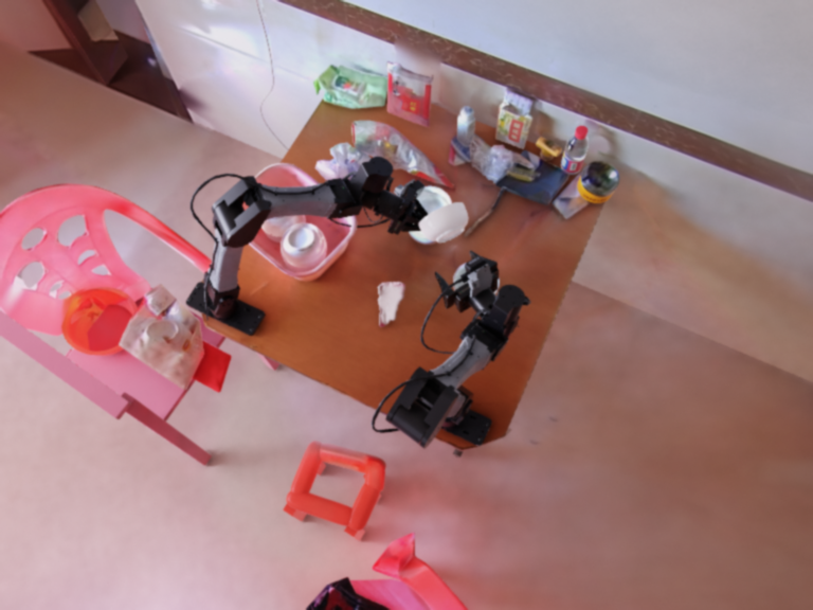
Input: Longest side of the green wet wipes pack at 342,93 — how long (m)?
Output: Approx. 0.21 m.
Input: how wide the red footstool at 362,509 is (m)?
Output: Approx. 0.26 m.
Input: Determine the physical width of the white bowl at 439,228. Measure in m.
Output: Approx. 0.11 m.
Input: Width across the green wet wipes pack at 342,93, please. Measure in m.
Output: Approx. 0.11 m.
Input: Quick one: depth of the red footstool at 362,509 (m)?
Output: Approx. 2.19 m.
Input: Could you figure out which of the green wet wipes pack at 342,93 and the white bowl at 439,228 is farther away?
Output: The green wet wipes pack.
